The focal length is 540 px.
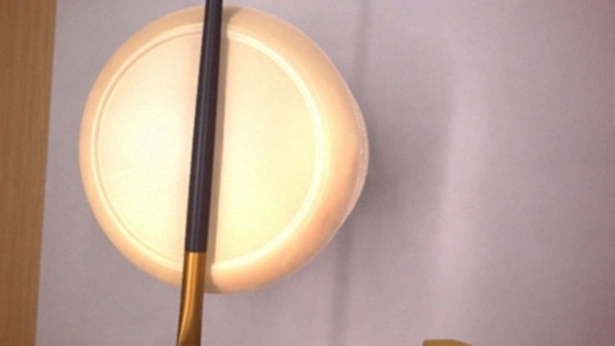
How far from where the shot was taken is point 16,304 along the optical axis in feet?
1.063

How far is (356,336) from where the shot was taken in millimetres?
273

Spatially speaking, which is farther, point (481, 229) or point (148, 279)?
point (148, 279)

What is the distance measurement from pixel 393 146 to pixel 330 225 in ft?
0.322

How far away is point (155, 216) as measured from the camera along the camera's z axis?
18.5cm

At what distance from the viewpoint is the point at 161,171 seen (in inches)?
7.24

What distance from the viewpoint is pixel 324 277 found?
0.275 m

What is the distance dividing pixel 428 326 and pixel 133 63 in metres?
0.185

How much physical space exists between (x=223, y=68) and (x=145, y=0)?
133 mm

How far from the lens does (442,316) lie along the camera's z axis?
10.48 inches

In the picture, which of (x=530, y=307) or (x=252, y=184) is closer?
(x=252, y=184)

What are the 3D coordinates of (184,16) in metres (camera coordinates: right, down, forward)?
(-0.042, -0.053, 0.182)

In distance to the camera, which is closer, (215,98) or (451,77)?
(215,98)

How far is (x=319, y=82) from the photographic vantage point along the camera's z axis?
175mm

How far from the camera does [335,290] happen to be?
0.274 m

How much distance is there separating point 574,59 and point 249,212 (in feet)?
0.577

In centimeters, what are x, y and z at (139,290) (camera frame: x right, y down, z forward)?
(-9.1, 6.4, 29.0)
